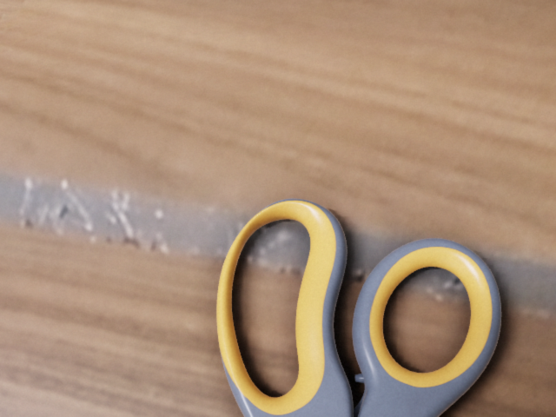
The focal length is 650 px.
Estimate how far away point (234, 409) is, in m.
0.197
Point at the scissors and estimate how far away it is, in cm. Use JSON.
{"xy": [322, 367], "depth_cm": 18.8}
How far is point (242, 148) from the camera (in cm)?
23.5
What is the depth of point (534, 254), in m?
0.212
